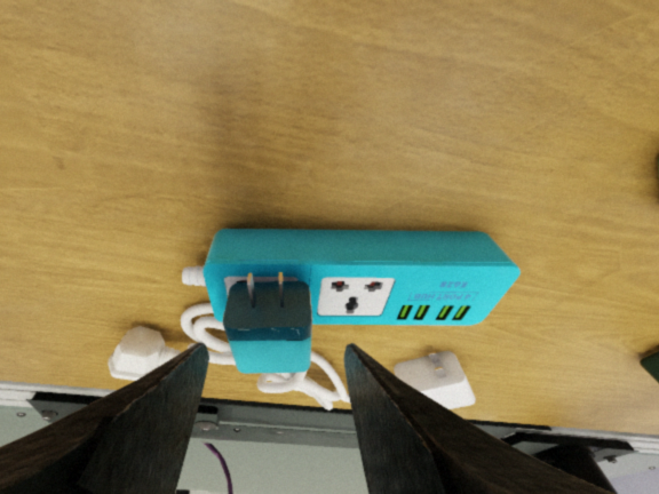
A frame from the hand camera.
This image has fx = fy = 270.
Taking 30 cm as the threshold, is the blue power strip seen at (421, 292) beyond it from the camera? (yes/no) no
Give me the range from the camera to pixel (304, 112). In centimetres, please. about 11 cm
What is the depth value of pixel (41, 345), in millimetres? about 192 mm
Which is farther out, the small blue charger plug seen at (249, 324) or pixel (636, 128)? pixel (636, 128)
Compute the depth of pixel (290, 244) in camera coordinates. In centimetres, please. about 14 cm
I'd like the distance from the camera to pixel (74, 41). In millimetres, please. about 84 mm
